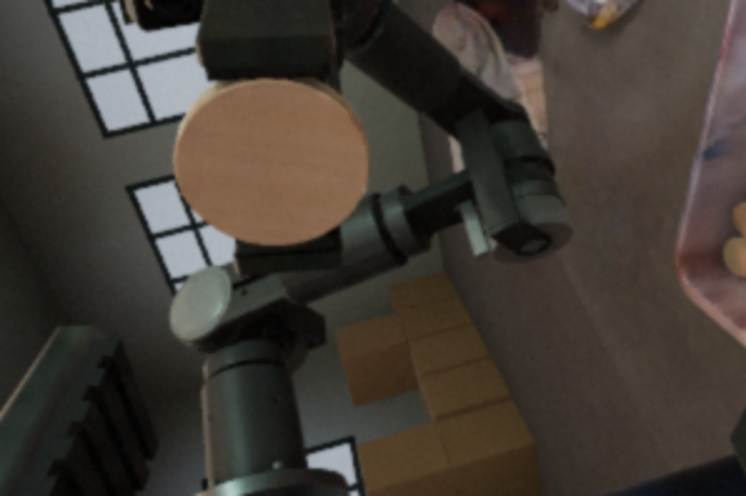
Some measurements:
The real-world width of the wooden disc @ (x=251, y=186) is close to 3 centimetres.
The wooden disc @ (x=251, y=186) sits 11 centimetres from the camera.
